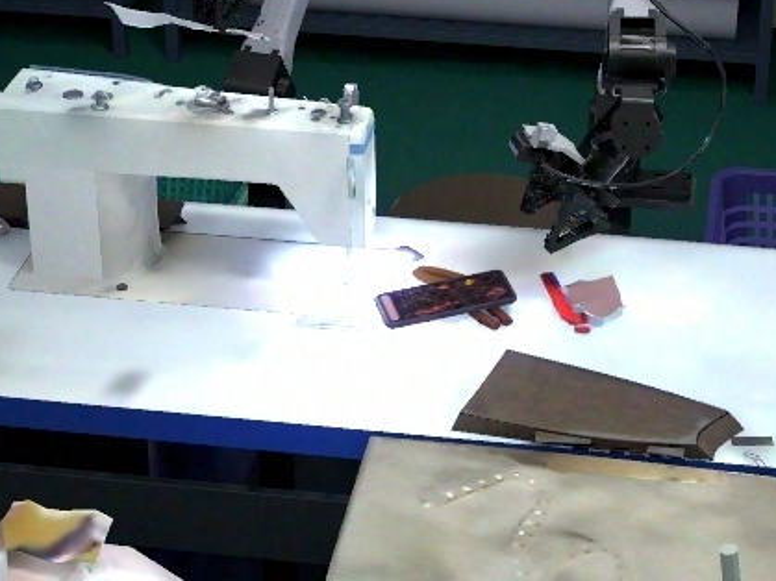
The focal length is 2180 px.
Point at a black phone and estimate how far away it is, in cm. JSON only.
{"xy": [412, 313], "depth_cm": 261.0}
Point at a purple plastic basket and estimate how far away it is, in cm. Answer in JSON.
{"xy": [721, 221], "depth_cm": 329.4}
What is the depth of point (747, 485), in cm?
232.9
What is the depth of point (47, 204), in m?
2.65
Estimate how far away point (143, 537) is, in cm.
275.2
